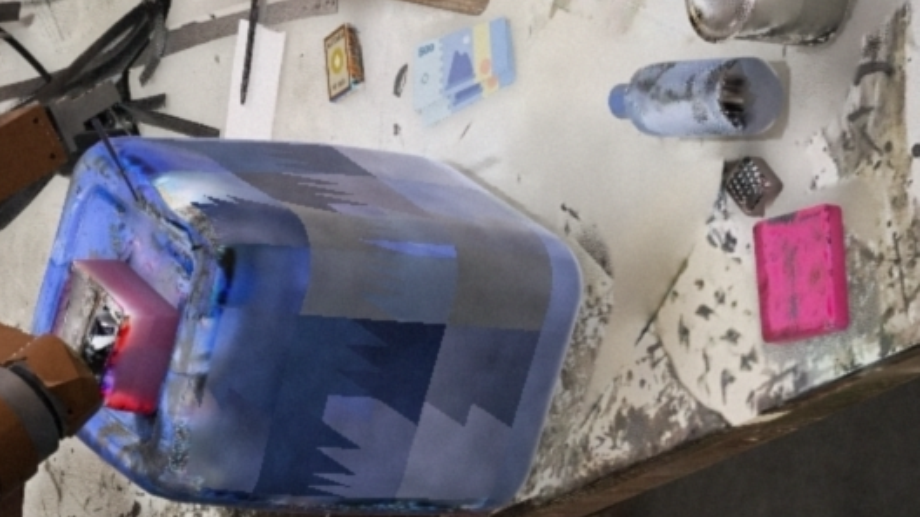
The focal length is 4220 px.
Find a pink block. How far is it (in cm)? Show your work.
Pixel: (791, 305)
Edges: (796, 210), (807, 337)
Span in pixels = √((807 − 796)² + (337 − 210)²) = 127 px
Real span ≈ 9.6 cm
Distance from the camera = focal length × real span / span in pixels = 4220 × 9.6 / 127 = 319.0 cm
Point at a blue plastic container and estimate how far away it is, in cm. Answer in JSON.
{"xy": [288, 329], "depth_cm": 319.7}
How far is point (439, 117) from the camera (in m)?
3.531
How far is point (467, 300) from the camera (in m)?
3.272
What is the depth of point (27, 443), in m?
2.486
